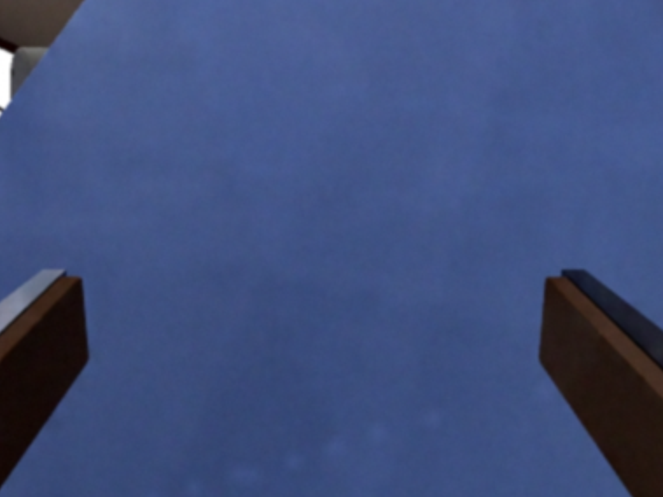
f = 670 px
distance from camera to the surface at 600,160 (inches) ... 10.0
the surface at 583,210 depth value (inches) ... 9.5
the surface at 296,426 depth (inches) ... 7.7
